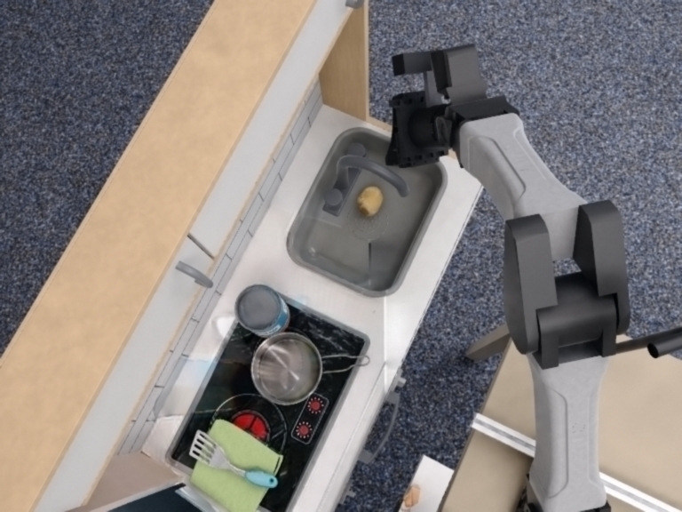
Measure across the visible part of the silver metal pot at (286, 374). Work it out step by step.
True size ≈ 8.1 cm
Edge pixels: (290, 332), (318, 383)
Apparent size = √((318 - 290)² + (383 - 332)²) = 58 px
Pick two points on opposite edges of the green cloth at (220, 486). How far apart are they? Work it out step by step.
True size ≈ 10.3 cm
Edge pixels: (191, 473), (259, 504)
Apparent size = √((259 - 191)² + (504 - 473)²) = 75 px
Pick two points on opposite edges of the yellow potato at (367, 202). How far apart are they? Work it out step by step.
True size ≈ 4.9 cm
Edge pixels: (360, 212), (379, 189)
Apparent size = √((379 - 360)² + (212 - 189)²) = 30 px
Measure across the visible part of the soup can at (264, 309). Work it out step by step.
True size ≈ 6.2 cm
Edge pixels: (246, 328), (279, 295)
Apparent size = √((279 - 246)² + (328 - 295)²) = 47 px
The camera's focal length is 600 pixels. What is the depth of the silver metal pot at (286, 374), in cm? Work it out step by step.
Distance = focal length × true size / apparent size = 600 × 8.1 / 58 = 83.8 cm
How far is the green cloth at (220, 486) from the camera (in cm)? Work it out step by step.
Distance = focal length × true size / apparent size = 600 × 10.3 / 75 = 82.4 cm
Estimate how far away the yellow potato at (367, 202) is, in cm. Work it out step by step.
Distance = focal length × true size / apparent size = 600 × 4.9 / 30 = 98.0 cm
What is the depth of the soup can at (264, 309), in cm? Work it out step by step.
Distance = focal length × true size / apparent size = 600 × 6.2 / 47 = 79.1 cm
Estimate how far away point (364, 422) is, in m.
0.845
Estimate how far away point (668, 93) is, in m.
1.514
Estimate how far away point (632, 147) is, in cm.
148.4
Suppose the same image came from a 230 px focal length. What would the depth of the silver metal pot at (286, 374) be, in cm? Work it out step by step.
Distance = focal length × true size / apparent size = 230 × 8.1 / 58 = 32.1 cm
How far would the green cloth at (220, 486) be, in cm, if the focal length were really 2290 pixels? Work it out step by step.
Distance = focal length × true size / apparent size = 2290 × 10.3 / 75 = 314.5 cm
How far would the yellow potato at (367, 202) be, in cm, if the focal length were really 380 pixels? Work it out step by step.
Distance = focal length × true size / apparent size = 380 × 4.9 / 30 = 62.1 cm
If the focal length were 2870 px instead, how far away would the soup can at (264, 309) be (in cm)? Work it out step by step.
Distance = focal length × true size / apparent size = 2870 × 6.2 / 47 = 378.6 cm
